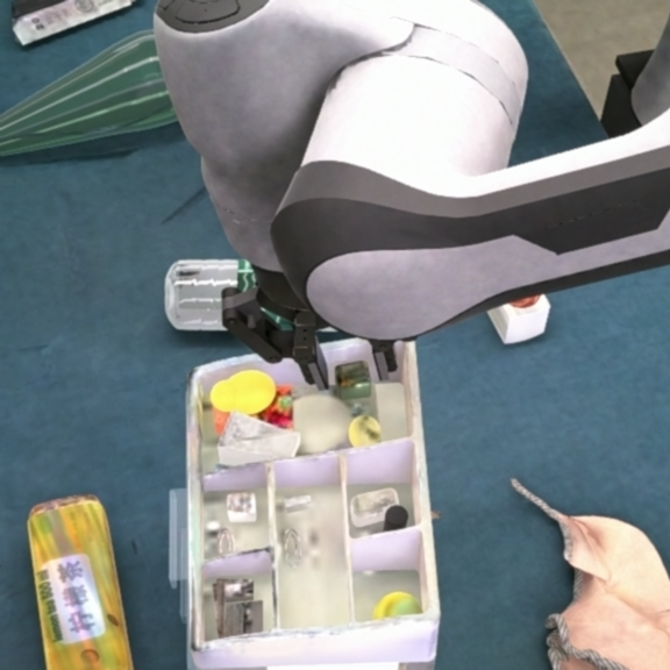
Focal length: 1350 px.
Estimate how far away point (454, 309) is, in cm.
60.8
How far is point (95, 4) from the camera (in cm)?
140.4
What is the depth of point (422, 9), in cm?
64.1
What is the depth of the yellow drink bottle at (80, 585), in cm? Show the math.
True size ≈ 5.8 cm
Opposite edges: (37, 592), (118, 580)
Size in pixels = √((118 − 37)² + (592 − 580)²) = 82 px
Distance = focal length × true size / size in pixels = 1350 × 5.8 / 82 = 95.5 cm
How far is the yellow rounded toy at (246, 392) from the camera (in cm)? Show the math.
True size ≈ 4.3 cm
Opposite edges: (211, 392), (275, 392)
Size in pixels = 275 − 211 = 64 px
Distance = focal length × true size / size in pixels = 1350 × 4.3 / 64 = 90.7 cm
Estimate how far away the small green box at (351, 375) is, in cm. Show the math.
True size ≈ 2.5 cm
Opposite edges: (350, 363), (355, 398)
Size in pixels = √((355 − 350)² + (398 − 363)²) = 35 px
Distance = focal length × true size / size in pixels = 1350 × 2.5 / 35 = 96.4 cm
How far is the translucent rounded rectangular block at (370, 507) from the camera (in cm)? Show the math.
True size ≈ 3.3 cm
Opposite edges: (350, 512), (398, 502)
Size in pixels = √((398 − 350)² + (512 − 502)²) = 49 px
Distance = focal length × true size / size in pixels = 1350 × 3.3 / 49 = 90.9 cm
